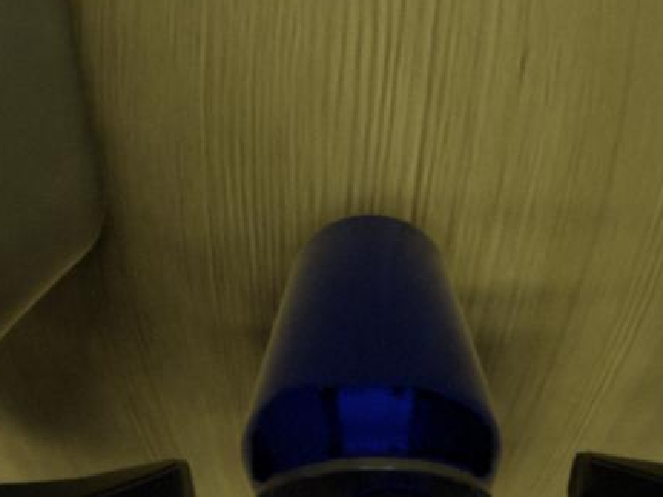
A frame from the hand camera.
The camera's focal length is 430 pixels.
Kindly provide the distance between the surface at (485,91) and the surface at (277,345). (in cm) 11.5 cm
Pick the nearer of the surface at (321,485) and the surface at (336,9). The surface at (321,485)
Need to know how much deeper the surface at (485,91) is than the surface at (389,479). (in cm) 6.8 cm
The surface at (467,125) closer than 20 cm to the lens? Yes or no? Yes
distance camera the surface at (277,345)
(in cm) 10.8 cm
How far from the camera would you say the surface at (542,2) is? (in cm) 12.6 cm
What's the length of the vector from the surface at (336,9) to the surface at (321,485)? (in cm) 14.5 cm
